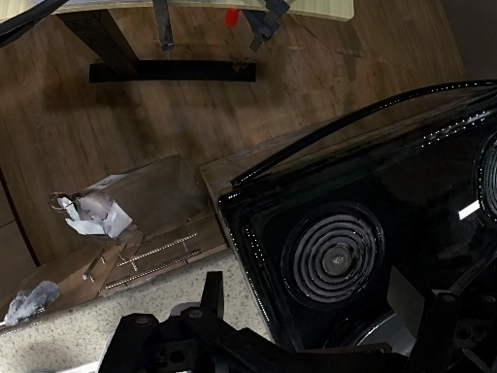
> How far ahead, along the approach direction, is point (282, 256) from the gripper fingers?
31.2 centimeters
> teleop check: sideways distance from claw to point (397, 126)?
right by 22.2 centimeters
> How far is it from the fingertips to point (130, 4)?
43.7 centimeters
> Tell me how much farther the gripper must advance to line up with point (397, 126).
36.3 centimeters
> Based on the wrist camera, what up or down move of the end effector aligns it with point (397, 126)?
up by 8.3 centimeters
